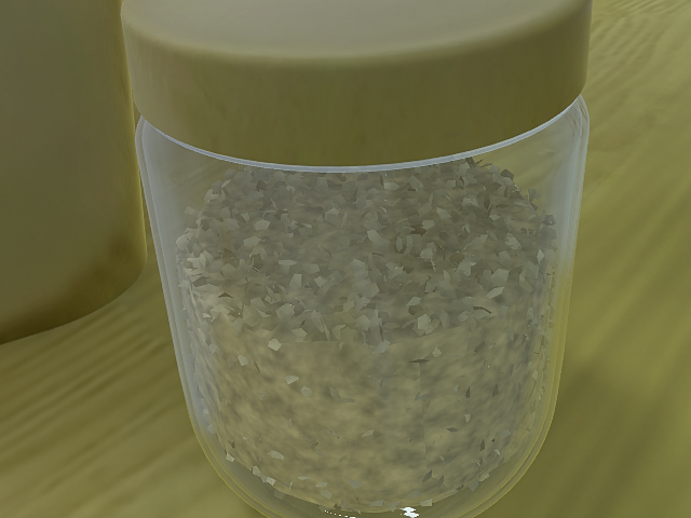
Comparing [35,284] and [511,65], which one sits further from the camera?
[35,284]

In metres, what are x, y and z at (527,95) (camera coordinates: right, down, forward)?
(0.027, -0.025, 0.130)

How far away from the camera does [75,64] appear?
0.728 feet

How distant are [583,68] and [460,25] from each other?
27 mm

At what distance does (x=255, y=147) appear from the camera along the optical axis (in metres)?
0.129

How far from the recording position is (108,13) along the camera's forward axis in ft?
0.748

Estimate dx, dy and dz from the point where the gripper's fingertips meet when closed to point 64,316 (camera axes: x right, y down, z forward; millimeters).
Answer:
(-87, -17, 149)

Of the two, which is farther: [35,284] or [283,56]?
[35,284]

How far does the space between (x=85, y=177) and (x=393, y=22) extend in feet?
0.439

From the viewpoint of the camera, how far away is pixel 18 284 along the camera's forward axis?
243mm

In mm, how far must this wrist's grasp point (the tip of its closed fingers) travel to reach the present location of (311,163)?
53

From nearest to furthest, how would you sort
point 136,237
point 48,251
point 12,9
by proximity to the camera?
point 12,9 < point 48,251 < point 136,237

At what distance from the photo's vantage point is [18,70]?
212 mm

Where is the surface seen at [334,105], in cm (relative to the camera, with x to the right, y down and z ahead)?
(-0.2, -2.2, 12.2)

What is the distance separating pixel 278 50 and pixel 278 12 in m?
0.019

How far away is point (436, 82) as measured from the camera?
0.122 m

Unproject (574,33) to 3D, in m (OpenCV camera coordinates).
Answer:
(0.036, -0.035, 0.135)

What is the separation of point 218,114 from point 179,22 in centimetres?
2.0

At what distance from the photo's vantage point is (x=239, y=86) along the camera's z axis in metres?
0.124

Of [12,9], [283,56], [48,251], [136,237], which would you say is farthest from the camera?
[136,237]

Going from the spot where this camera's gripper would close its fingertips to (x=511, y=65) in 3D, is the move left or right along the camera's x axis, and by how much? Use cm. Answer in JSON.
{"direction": "right", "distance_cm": 2.0}

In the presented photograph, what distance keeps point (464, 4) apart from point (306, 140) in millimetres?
36

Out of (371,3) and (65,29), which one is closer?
(371,3)

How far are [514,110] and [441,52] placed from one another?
0.055 ft

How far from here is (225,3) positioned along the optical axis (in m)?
0.146

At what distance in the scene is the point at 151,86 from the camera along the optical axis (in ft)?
0.451
